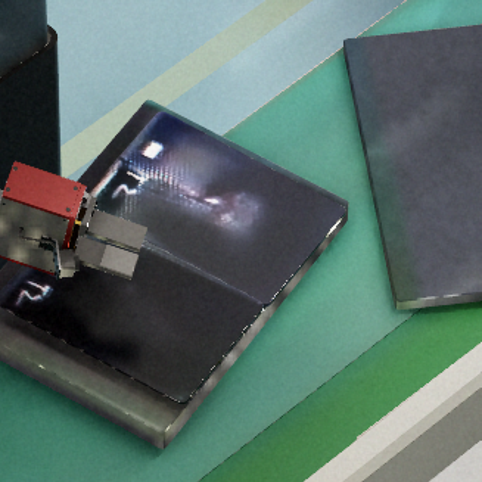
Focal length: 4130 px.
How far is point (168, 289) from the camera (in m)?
4.603
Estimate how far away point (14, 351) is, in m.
4.574
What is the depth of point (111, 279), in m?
4.616
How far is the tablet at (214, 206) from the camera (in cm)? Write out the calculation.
Physical size ≈ 25.8 cm
Endpoints: (119, 154), (309, 259)
Apparent size = √((309 − 119)² + (259 − 154)²) = 217 px
Distance = focal length × physical size ÷ apparent size = 4130 × 25.8 ÷ 217 = 491.0 cm
